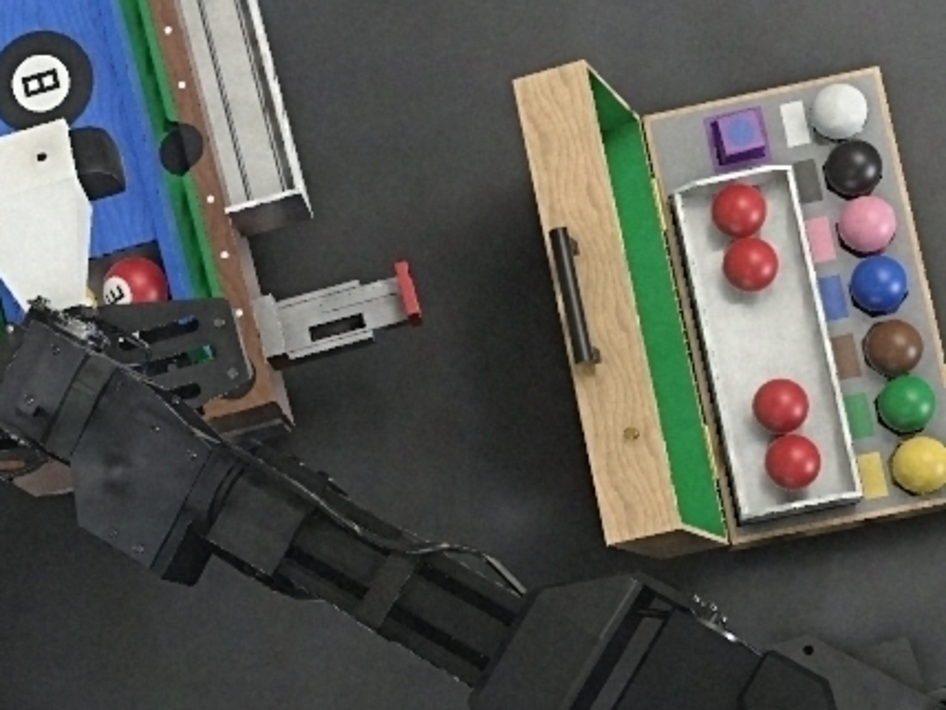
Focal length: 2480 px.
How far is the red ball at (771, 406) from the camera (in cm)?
130.5
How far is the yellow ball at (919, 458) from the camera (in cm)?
130.5
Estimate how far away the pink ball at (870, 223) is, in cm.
126.2
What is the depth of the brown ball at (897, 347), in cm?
126.2
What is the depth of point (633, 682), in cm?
92.7
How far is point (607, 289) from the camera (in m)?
1.232
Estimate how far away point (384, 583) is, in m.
0.978
